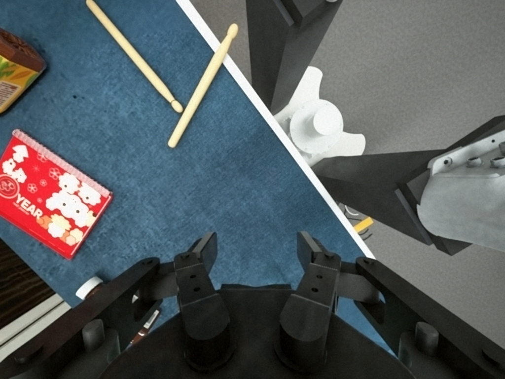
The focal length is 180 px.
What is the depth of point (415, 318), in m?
0.061
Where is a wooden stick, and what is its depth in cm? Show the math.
Location: (191, 110)
Edge pixels: (169, 146), (236, 25)
Size in the image = √((236 - 169)² + (146 - 25)²) = 138 px
True size ≈ 23.5 cm
Distance = focal length · true size / size in the image = 180 · 23.5 / 138 = 30.7 cm
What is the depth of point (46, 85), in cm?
33.5
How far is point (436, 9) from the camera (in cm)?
91.4
